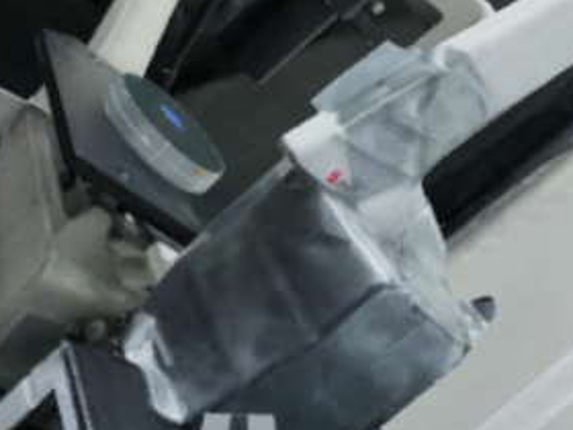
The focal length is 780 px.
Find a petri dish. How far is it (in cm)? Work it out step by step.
Location: (113, 111)
Opposite edges: (102, 97), (193, 192)
Size in the image = sqrt((193 - 102)^2 + (192 - 97)^2) = 132 px
Physical size: about 8.3 cm
Distance from the camera = focal length * physical size / size in the image = 780 * 8.3 / 132 = 49.0 cm
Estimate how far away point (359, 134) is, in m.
0.34
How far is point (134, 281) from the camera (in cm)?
43.2
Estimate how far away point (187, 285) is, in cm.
37.4
